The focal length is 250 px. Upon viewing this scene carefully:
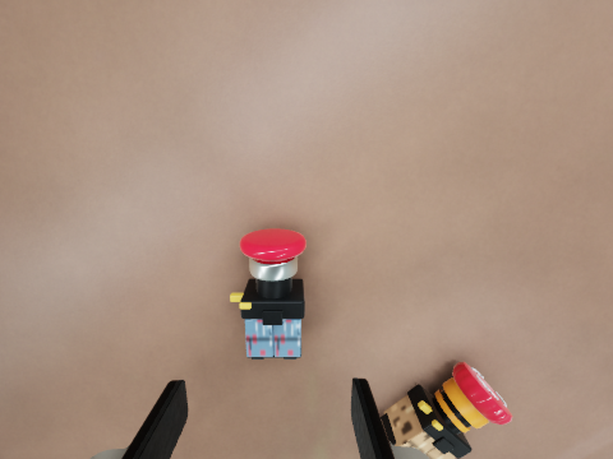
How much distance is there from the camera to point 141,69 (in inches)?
5.76

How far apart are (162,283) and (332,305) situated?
4.88 inches

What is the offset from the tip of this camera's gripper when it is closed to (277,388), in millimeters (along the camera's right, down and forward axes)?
(-6, 52, 75)

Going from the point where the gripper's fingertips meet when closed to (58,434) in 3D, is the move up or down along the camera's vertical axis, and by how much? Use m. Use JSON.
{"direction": "down", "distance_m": 0.094}

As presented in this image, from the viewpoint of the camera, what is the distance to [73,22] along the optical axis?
139 mm

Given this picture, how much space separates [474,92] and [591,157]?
0.09m

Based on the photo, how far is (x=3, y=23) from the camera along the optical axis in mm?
137

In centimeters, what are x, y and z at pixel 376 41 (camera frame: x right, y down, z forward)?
(4.1, -11.2, 15.1)

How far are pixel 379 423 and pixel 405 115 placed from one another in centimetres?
16.2

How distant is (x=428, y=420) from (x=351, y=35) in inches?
9.97

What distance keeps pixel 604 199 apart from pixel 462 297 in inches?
4.45

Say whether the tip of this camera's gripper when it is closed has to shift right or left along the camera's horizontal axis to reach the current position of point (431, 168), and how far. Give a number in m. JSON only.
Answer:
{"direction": "right", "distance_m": 0.099}

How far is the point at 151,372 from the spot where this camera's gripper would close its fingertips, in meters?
0.13

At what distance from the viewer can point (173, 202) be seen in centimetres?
16.3

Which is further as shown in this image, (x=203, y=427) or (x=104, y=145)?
(x=203, y=427)

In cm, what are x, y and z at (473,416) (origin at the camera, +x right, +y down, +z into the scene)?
(10.9, 12.4, 17.0)

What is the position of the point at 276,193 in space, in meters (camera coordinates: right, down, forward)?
(-0.021, -0.024, 0.166)

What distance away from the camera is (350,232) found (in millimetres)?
174

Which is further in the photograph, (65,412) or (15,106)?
(65,412)

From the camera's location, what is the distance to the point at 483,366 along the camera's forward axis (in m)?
0.20

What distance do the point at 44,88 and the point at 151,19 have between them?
79mm

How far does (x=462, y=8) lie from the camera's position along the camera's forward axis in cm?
15.0

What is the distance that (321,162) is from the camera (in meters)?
0.16

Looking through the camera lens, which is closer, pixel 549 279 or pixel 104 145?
pixel 104 145

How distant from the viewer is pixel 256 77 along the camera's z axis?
151 mm
